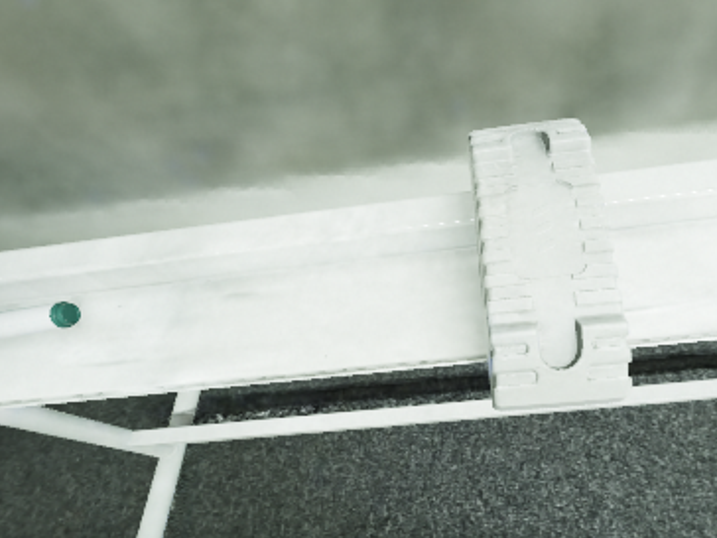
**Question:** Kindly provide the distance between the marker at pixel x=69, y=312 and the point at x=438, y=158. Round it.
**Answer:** I get 44 centimeters.

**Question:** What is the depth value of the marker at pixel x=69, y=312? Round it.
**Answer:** Close to 32 centimeters.

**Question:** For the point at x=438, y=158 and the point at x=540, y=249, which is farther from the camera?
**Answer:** The point at x=438, y=158, it's more distant.

